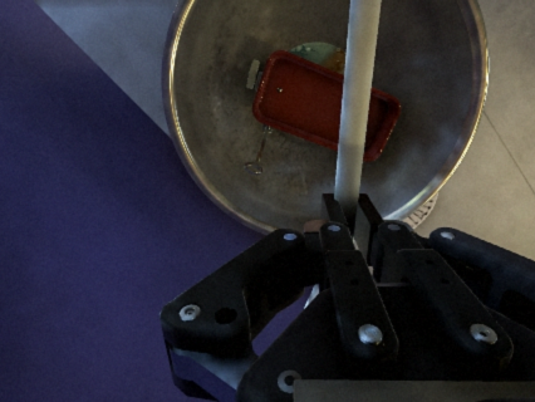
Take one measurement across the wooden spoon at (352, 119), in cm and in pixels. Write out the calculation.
Actual span ≈ 1.1 cm
Edges: (340, 118), (366, 121)
Span in the image = sqrt((366 - 340)^2 + (121 - 118)^2) = 26 px
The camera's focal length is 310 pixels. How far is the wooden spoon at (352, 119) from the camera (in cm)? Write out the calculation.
Depth = focal length * actual span / span in the image = 310 * 1.1 / 26 = 13.1 cm
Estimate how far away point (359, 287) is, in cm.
8.3
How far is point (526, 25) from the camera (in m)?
0.238
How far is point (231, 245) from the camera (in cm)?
30.9
